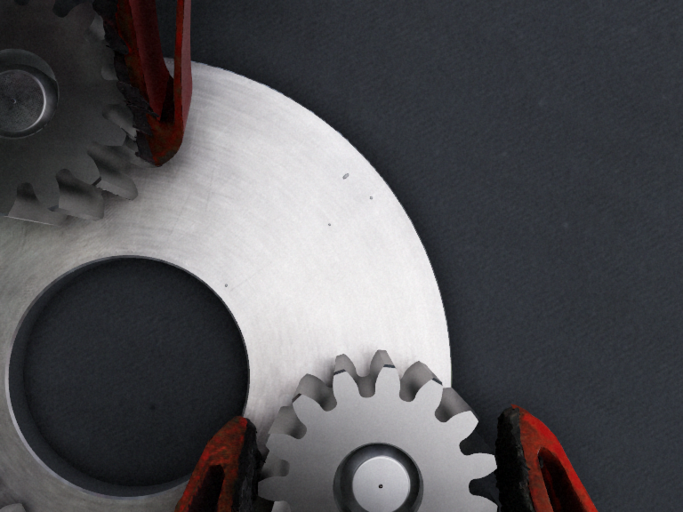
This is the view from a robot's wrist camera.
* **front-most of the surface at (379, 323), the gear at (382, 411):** The gear at (382, 411)
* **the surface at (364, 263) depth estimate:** 14.7 centimeters
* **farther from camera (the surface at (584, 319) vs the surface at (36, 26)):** The surface at (584, 319)
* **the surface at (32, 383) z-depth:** 15.3 centimeters
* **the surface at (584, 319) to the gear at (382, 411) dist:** 6.1 centimeters
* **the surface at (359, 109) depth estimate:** 15.6 centimeters
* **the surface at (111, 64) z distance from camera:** 12.1 centimeters
